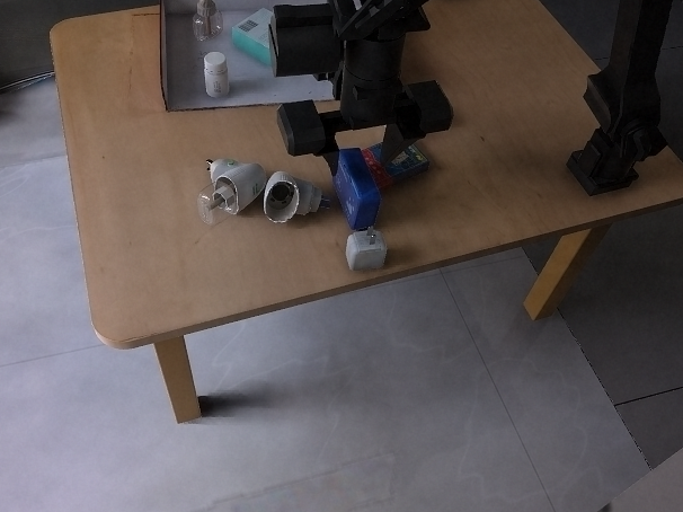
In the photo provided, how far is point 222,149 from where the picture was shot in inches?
34.65

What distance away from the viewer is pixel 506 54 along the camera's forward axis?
1047mm

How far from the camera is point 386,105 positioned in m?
0.68

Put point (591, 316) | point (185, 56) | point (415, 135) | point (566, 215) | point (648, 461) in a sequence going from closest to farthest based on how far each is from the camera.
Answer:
point (415, 135)
point (566, 215)
point (185, 56)
point (648, 461)
point (591, 316)

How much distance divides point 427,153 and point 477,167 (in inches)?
2.69

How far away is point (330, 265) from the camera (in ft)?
2.58

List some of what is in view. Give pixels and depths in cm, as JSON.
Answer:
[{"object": "blue plastic box", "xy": [357, 212], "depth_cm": 78.4}, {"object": "white plug-in vaporizer", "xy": [285, 186], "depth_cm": 81.1}, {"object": "clear refill bottle", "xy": [206, 26], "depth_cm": 97.7}, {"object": "white charger plug", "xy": [369, 249], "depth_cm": 75.1}]

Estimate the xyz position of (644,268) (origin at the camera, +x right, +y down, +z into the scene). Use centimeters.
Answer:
(58.5, 2.4, 132.0)

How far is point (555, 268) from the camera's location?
1.12 meters

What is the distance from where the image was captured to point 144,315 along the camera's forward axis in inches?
28.55

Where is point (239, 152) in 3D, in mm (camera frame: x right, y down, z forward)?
(-137, -138, 879)

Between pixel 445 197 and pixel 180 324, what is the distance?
372 millimetres

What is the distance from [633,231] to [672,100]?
0.46 m

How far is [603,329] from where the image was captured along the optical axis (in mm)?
1229

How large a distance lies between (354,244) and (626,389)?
2.181 feet

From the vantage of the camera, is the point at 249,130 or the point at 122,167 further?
the point at 249,130

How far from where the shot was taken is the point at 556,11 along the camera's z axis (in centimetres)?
182.2

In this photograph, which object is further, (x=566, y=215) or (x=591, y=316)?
(x=591, y=316)
